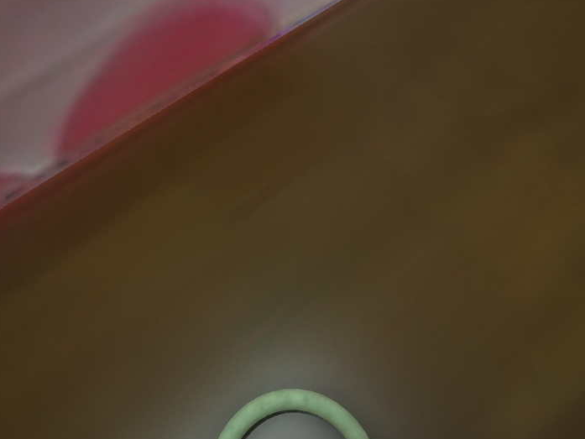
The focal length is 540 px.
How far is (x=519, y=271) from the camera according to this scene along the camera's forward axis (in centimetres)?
14.8

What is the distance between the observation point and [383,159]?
168 millimetres

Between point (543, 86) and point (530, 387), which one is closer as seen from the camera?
point (530, 387)

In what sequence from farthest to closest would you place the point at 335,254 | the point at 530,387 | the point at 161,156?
1. the point at 161,156
2. the point at 335,254
3. the point at 530,387

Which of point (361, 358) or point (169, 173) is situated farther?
point (169, 173)

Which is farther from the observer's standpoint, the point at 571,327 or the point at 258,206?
the point at 258,206

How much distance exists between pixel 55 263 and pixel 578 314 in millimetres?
146

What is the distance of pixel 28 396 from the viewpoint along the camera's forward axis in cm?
14.0

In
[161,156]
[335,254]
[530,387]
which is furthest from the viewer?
[161,156]

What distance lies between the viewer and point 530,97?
0.176 meters

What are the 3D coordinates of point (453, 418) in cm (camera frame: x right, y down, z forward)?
(4.0, 4.9, 13.1)

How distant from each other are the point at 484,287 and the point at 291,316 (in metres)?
0.054

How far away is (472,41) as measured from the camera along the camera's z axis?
0.189 metres

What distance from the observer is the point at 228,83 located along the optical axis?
0.187m

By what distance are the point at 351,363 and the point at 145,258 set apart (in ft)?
0.217

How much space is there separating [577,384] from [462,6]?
0.448ft

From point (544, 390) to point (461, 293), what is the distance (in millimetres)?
31

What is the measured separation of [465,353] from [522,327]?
1.7cm

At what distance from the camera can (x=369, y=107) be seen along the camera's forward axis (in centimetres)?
17.8

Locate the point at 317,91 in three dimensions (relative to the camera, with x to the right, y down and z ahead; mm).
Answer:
(9, -44, 183)

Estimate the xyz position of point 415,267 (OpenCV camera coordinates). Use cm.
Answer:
(3.4, 1.3, 15.0)

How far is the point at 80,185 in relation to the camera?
17.1cm

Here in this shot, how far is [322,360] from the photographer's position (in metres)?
0.140
